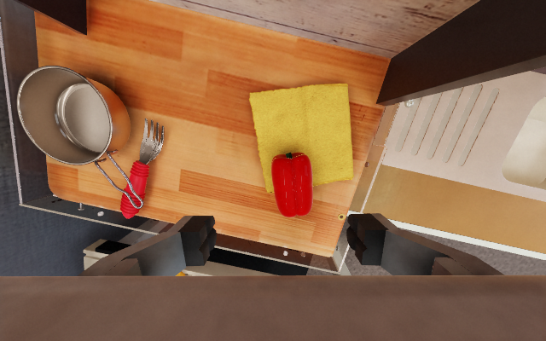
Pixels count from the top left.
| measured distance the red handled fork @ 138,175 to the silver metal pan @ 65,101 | 0.126 m. |
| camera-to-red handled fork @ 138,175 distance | 0.208 m. |
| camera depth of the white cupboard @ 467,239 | 0.312 m. |
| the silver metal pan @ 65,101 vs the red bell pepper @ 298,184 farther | The silver metal pan. |
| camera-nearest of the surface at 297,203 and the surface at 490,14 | The surface at 490,14. |
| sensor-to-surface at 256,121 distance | 0.196 m. |
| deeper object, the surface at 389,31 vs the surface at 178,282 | The surface at 389,31. |
